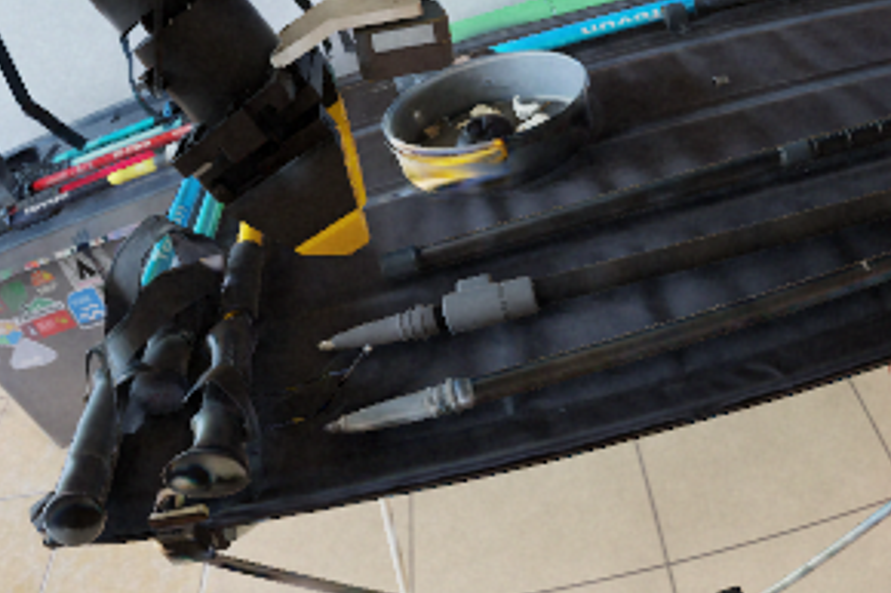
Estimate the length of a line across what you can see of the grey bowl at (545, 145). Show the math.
True span: about 14.1 cm
Opposite edges: (390, 149), (586, 100)
Span in the image = sqrt((586 - 390)^2 + (149 - 100)^2) = 202 px
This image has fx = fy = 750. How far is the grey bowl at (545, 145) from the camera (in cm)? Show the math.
Depth = focal length * true span / span in the image = 750 * 14.1 / 202 = 52.4 cm
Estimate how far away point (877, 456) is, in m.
0.77
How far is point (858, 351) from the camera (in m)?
0.31
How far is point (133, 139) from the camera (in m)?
1.03
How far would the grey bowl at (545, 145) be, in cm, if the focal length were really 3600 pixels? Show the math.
Depth = focal length * true span / span in the image = 3600 * 14.1 / 202 = 251.3 cm
